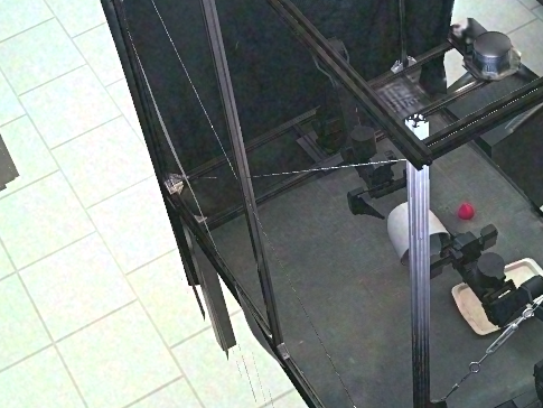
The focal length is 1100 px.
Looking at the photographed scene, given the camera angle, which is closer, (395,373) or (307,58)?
(395,373)

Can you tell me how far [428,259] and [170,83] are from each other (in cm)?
136.1

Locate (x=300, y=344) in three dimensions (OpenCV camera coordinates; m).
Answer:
(0.069, 0.332, 2.594)

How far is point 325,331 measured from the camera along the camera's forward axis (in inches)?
102.73

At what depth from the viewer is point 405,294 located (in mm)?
2647

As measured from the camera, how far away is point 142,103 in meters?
2.666

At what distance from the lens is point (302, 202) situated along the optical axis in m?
2.859

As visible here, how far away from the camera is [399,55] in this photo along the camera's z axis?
10.043 feet

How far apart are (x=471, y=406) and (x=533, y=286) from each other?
1.300 feet

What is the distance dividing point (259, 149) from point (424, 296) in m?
1.492

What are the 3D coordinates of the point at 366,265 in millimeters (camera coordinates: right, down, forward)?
(235, 150, 2713)

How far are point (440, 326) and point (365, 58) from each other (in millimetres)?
888

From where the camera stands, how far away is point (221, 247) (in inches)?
110.22

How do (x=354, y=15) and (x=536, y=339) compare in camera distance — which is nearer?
(x=536, y=339)

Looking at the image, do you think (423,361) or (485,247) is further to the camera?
(485,247)

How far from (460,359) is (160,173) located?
936 mm

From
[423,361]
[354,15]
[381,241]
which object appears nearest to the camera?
[423,361]

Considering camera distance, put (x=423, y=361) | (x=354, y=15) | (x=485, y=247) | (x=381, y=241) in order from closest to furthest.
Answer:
(x=423, y=361)
(x=485, y=247)
(x=381, y=241)
(x=354, y=15)

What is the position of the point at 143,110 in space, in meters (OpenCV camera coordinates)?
(-0.315, -0.231, 2.698)

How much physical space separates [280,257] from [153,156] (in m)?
0.430

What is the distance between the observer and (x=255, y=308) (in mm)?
2649

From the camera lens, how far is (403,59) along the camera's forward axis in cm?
307.0

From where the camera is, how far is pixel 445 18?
3.153m
